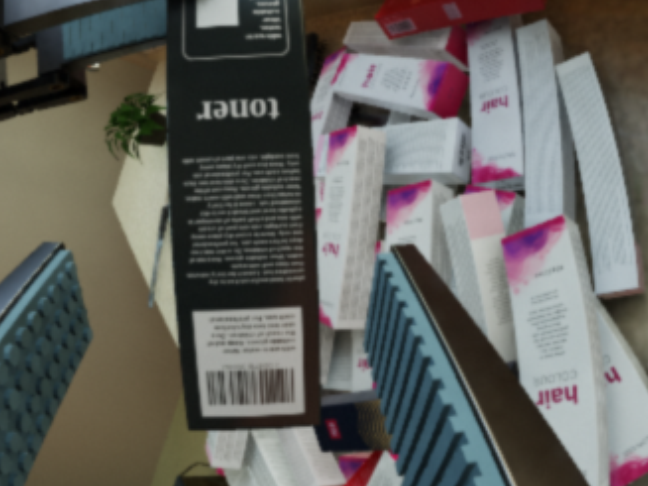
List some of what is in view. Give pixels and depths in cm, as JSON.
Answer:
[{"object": "black box", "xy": [264, 215], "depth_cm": 11.5}]

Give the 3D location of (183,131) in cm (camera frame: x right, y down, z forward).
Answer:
(-3.8, -3.0, 11.0)

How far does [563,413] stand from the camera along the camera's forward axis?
203 millimetres

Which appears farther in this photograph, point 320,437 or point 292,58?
point 320,437

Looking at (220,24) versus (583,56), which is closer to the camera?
(220,24)

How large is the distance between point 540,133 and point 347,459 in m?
0.306

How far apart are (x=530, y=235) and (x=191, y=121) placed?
212 millimetres

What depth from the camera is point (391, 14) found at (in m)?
0.352

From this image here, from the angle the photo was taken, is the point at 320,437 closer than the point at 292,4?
No

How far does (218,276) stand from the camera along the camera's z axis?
0.115 meters

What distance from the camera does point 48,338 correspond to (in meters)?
0.061

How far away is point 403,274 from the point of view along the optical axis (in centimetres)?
7.2

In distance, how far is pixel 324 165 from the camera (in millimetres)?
422

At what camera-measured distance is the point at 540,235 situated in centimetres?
23.9

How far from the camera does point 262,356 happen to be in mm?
119

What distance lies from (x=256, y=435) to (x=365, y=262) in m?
0.206

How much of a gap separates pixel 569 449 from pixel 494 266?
121 mm

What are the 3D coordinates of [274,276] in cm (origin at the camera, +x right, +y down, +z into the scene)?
(-1.3, 0.9, 11.7)
